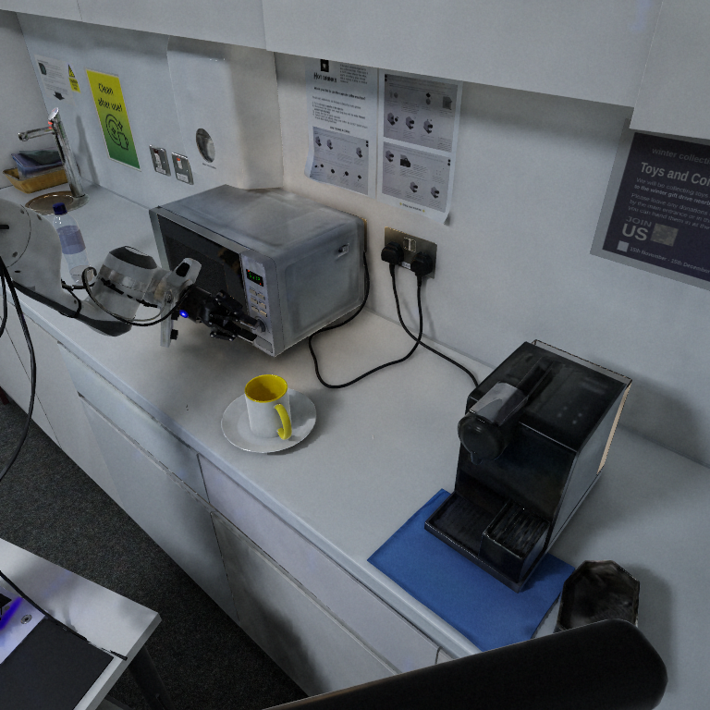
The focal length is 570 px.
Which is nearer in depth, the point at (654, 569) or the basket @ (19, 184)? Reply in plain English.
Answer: The nearer one is the point at (654, 569).
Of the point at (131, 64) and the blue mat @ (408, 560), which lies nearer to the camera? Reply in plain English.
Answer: That's the blue mat @ (408, 560).
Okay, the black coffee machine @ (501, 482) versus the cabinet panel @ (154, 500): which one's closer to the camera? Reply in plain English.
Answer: It looks like the black coffee machine is nearer.
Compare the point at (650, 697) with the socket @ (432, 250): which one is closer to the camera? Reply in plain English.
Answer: Closer: the point at (650, 697)
